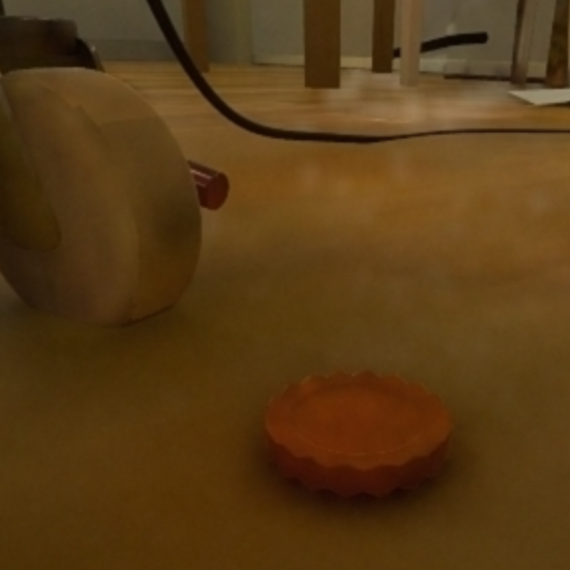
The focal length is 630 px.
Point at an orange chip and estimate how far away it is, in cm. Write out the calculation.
Position in the image: (341, 414)
Endpoints: (265, 433), (451, 433)
Span in pixels = 451 - 265 = 186 px
True span ≈ 3.0 cm
Depth = focal length * true span / span in pixels = 630 * 3.0 / 186 = 10.2 cm
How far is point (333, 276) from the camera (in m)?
0.20
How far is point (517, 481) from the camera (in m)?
0.10
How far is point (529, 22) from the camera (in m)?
1.39
